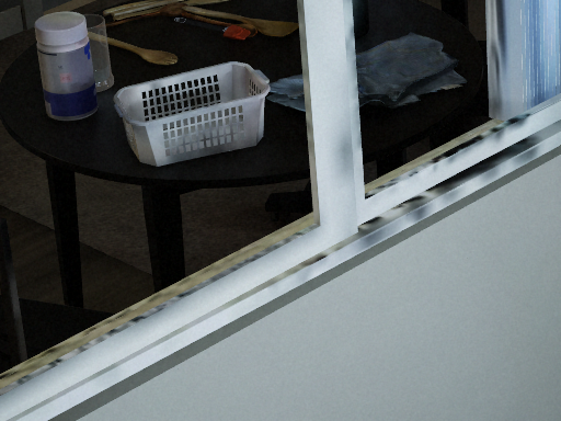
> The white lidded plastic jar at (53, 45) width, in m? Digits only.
0.11
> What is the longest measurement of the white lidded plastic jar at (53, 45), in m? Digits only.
0.23
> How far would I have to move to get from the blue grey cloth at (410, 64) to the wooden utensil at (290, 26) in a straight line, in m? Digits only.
0.37
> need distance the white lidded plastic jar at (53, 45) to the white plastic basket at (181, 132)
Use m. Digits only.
0.32
